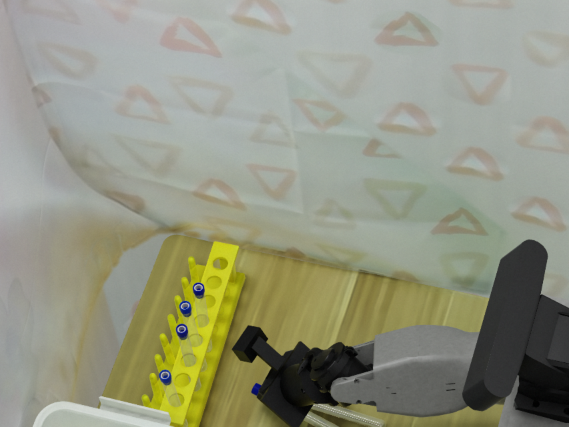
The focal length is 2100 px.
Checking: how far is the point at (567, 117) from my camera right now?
Roughly 264 cm from the viewpoint.
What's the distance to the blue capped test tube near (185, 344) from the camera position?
283 cm from the camera.
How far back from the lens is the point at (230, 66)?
Roughly 270 cm.
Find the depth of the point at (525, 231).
It's about 289 cm away.
